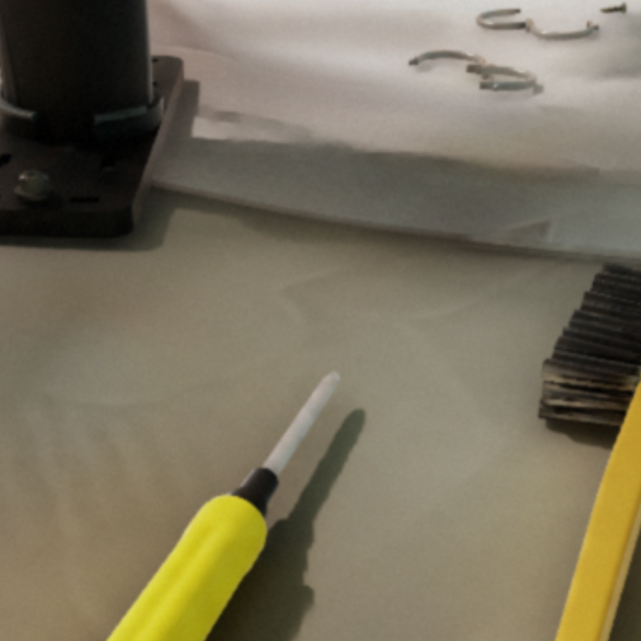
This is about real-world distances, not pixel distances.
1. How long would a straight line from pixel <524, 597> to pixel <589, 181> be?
247mm
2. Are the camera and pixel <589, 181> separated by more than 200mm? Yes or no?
yes
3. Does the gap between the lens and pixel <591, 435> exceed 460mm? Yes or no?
no
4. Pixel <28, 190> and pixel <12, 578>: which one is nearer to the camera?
pixel <12, 578>
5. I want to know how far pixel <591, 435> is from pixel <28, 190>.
210mm
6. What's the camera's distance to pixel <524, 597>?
184mm
